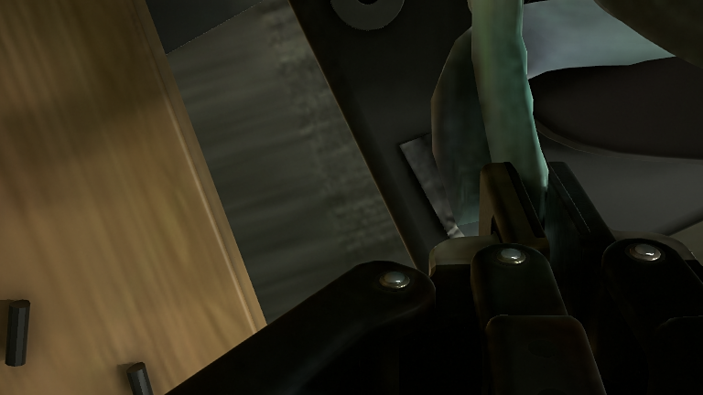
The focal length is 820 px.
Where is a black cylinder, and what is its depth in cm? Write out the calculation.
Pixel: (14, 358)
Edge pixels: (15, 366), (20, 300)
Size in pixels = sqrt((20 - 15)^2 + (366 - 300)^2) = 66 px
Actual size: about 2.9 cm
Depth = focal length * actual size / size in pixels = 820 * 2.9 / 66 = 36.0 cm
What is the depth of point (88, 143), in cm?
36.0
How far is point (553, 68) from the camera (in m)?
0.237
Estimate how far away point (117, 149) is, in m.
0.360
